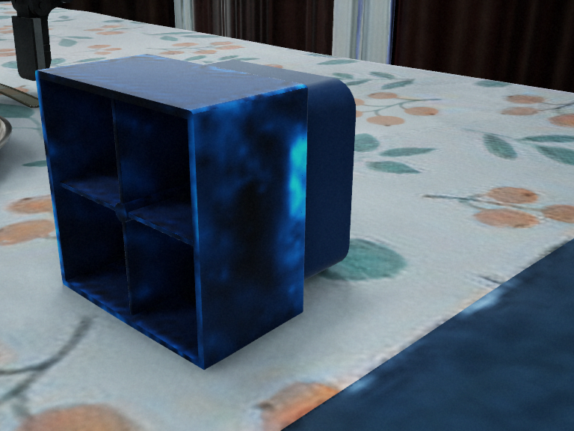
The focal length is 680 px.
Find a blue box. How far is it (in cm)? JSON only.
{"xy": [206, 204], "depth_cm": 14.8}
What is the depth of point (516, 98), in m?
0.412
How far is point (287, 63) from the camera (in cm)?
52.8
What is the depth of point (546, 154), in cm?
31.5
